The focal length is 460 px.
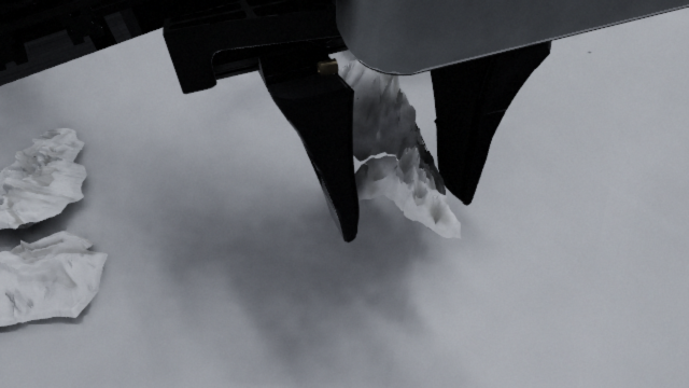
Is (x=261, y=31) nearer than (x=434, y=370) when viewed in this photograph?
Yes

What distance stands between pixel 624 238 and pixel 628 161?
0.060 meters

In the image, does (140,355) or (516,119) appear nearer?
(140,355)

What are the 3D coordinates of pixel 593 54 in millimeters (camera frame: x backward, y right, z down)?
(-347, 187, -105)

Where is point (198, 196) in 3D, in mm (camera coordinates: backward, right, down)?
(-275, -87, 2)

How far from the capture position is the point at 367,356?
0.207m

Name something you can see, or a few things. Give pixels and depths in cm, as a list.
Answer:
- white crumpled tissue (70, 278): 23.4 cm

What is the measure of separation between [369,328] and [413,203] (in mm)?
71

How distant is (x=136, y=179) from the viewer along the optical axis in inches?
11.31

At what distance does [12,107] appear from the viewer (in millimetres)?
343

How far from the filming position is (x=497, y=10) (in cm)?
7.6

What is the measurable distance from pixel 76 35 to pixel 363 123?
0.370 meters

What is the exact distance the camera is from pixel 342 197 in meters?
0.174

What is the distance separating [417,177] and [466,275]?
0.241 ft

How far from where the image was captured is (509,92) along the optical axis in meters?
0.167

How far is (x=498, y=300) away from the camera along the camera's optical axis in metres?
0.221

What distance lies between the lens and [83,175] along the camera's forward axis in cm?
28.4

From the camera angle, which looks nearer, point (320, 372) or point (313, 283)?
point (320, 372)
